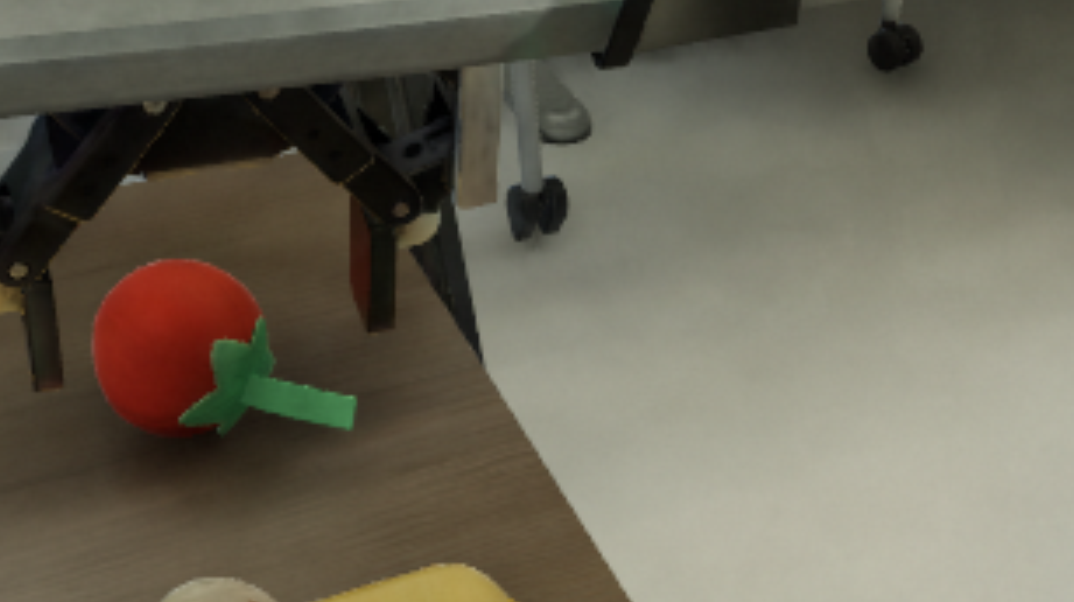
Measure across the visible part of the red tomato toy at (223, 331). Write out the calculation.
Real size ≈ 5.2 cm
Endpoints: (223, 269), (223, 436)
Apparent size = 436 − 269 = 167 px
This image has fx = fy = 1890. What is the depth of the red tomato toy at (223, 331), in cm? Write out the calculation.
Depth = focal length × real size ÷ apparent size = 1890 × 5.2 ÷ 167 = 58.9 cm
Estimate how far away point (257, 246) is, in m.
0.67
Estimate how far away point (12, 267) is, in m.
0.45
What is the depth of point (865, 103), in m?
2.22
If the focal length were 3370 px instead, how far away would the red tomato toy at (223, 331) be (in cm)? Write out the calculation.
Depth = focal length × real size ÷ apparent size = 3370 × 5.2 ÷ 167 = 104.9 cm
